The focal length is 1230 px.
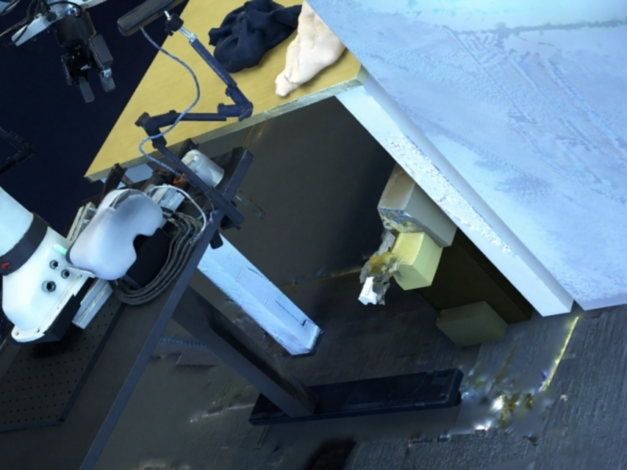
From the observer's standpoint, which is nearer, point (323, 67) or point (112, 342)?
point (112, 342)

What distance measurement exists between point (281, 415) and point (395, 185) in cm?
75.6

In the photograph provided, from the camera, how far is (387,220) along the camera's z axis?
262.2 centimetres

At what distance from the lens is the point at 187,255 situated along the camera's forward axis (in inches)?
90.58

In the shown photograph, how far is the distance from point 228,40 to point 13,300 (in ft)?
2.493

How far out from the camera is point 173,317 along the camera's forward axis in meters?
2.808

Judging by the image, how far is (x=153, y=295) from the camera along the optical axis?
2.289 metres

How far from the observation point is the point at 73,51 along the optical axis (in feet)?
7.877

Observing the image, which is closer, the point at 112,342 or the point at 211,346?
the point at 112,342

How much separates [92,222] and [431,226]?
72.3 centimetres

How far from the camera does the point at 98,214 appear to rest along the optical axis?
7.534 feet

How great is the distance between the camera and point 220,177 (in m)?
2.434

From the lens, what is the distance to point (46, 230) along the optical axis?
2.378 meters

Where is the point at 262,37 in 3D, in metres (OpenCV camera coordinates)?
(-0.111, -0.430, 2.680)

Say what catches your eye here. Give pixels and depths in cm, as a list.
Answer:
- headset (115, 252): 227.0 cm

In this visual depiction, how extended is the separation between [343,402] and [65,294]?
0.824 meters

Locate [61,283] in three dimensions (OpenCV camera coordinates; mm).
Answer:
(-486, 93, 2374)

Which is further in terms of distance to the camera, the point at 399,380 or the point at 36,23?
the point at 399,380
